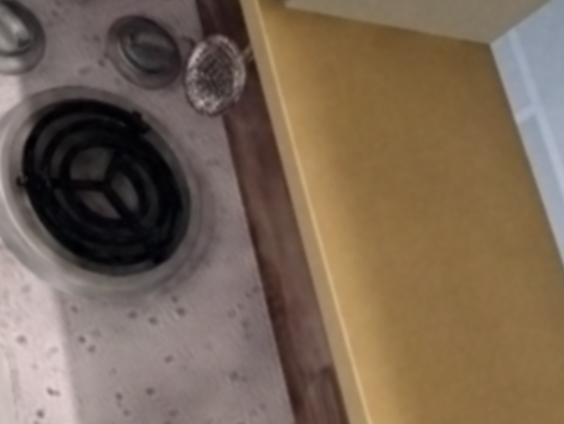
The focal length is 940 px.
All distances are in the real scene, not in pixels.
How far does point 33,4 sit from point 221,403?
0.270 metres

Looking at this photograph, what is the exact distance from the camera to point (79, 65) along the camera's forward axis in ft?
1.929

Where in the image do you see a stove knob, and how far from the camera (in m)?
[133,42], 0.597 m

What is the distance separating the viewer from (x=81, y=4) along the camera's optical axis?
1.996ft

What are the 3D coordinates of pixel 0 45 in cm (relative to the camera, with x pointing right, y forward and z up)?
(-16.1, 54.5, 9.5)

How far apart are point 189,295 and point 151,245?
0.040m

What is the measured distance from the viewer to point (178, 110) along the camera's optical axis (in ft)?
2.031

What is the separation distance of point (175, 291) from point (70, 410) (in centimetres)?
9.9

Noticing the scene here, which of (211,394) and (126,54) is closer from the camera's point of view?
(211,394)

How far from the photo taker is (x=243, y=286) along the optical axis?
591 mm

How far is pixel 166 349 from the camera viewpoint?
54.2 cm

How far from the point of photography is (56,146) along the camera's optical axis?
534 mm

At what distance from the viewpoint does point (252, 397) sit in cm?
56.2

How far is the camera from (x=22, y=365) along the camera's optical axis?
490 millimetres

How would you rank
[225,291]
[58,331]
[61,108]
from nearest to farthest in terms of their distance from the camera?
[58,331], [61,108], [225,291]

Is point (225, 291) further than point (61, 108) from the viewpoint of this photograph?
Yes

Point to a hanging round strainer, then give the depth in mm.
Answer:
[227, 54], 537 mm

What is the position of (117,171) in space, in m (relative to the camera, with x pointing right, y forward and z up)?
(-0.098, 0.561, 0.024)
